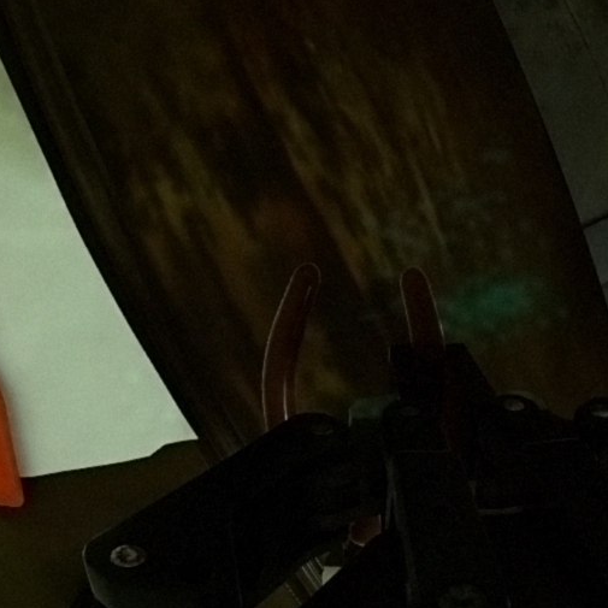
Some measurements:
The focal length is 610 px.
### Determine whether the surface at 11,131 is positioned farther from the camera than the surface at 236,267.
No

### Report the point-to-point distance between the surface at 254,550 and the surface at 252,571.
Roughly 4 millimetres

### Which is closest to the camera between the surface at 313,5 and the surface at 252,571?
The surface at 252,571

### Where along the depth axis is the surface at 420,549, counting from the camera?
Roughly 76 millimetres

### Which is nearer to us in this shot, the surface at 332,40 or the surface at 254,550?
The surface at 254,550

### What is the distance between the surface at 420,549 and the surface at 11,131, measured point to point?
Roughly 222 millimetres

